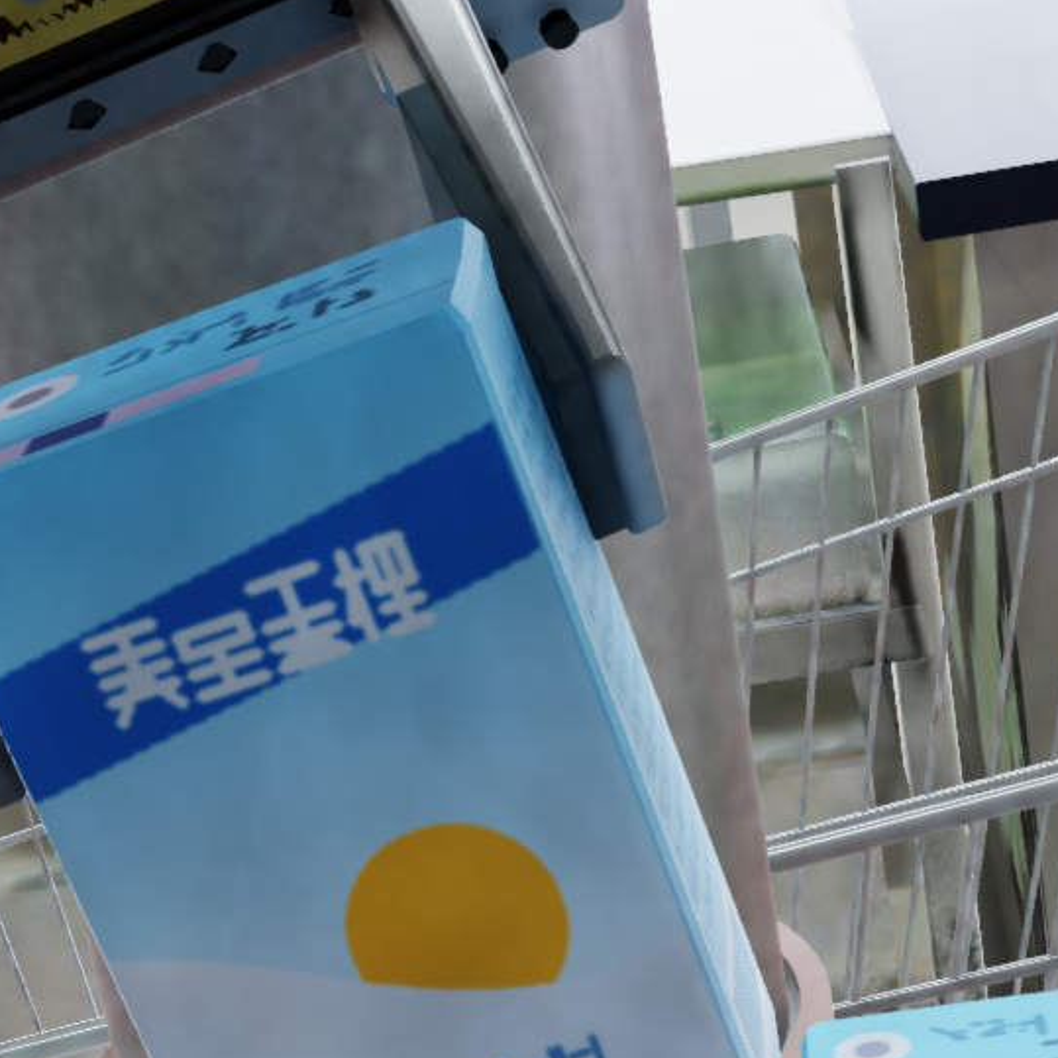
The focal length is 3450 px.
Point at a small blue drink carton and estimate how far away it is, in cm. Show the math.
Position in the image: (419, 762)
Edge pixels: (78, 900), (653, 685)
Apparent size = √((653 - 78)² + (900 - 685)²) = 614 px
Real size ≈ 5.5 cm
Distance = focal length · real size / apparent size = 3450 · 5.5 / 614 = 30.9 cm
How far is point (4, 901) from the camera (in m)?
1.55
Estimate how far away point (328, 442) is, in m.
0.28
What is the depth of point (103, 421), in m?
0.29
